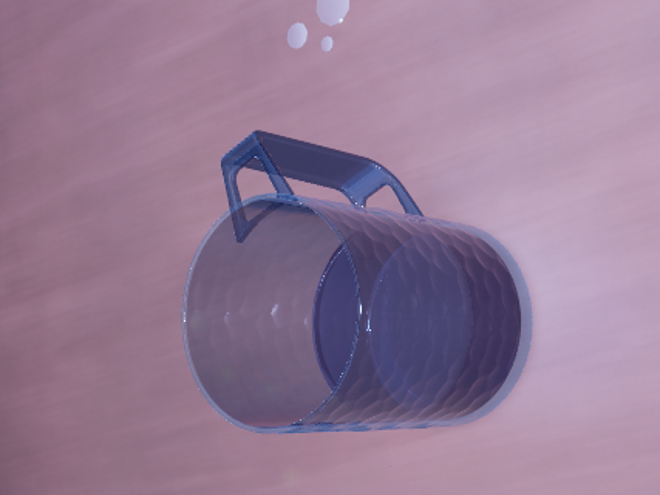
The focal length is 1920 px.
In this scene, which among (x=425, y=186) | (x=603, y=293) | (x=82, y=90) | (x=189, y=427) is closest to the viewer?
(x=603, y=293)

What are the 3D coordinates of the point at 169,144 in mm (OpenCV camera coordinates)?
(-65, -42, 775)

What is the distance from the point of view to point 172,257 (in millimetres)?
770

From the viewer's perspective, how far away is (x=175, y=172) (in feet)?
2.533

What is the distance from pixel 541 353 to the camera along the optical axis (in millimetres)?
653

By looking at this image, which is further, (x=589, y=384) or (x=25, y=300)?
(x=25, y=300)

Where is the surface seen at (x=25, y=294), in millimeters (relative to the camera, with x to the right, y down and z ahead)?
(-131, 20, 826)

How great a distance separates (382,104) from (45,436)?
0.220 metres

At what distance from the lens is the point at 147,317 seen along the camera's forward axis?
777mm

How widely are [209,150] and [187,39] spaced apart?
0.048m

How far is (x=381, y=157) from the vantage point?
0.704 meters

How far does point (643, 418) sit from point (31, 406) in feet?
0.984

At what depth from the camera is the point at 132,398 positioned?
779mm

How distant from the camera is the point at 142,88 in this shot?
788 mm

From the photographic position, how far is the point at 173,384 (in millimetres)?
764

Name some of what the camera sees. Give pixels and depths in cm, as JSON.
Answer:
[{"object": "clear cup", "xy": [322, 299], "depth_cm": 67.2}]

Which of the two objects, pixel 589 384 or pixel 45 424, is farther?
pixel 45 424
